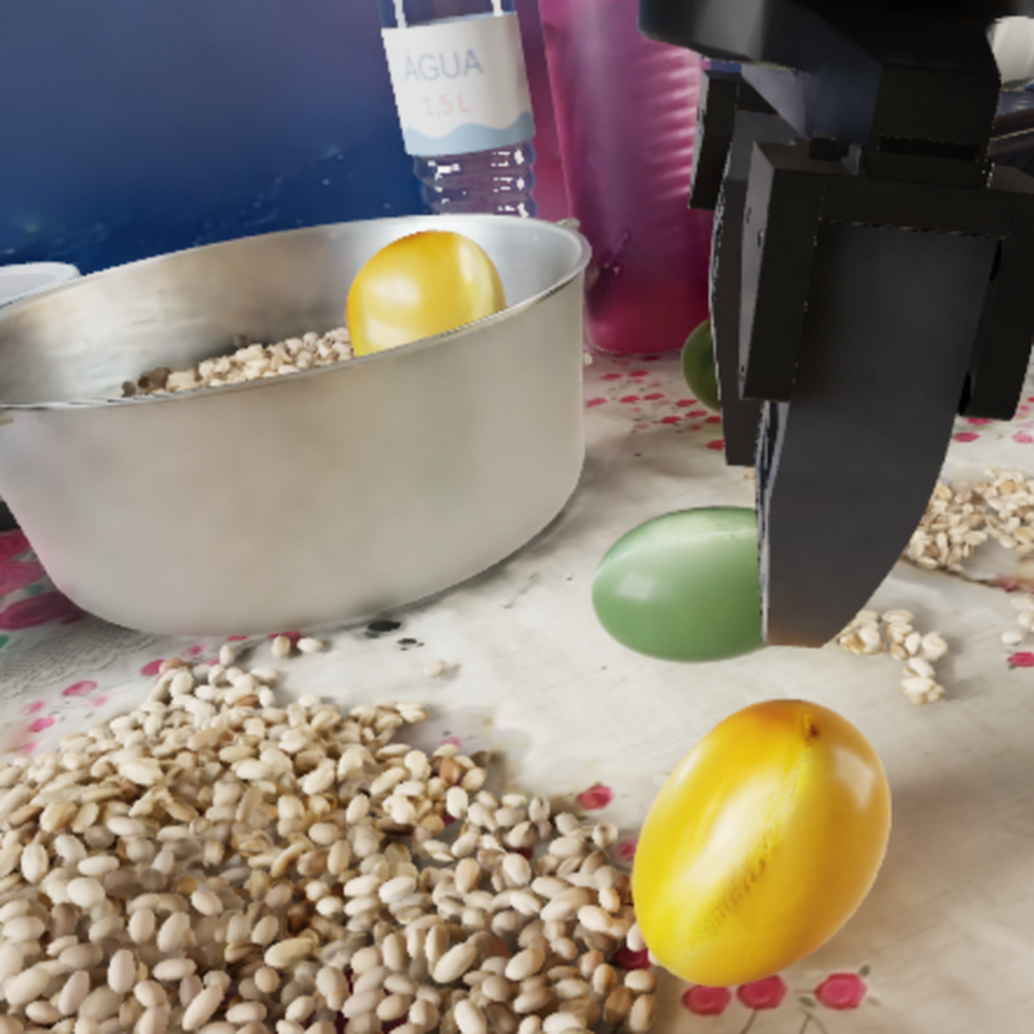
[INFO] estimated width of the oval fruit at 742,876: 7.3 centimeters.
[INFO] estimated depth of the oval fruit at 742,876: 26.3 centimeters.
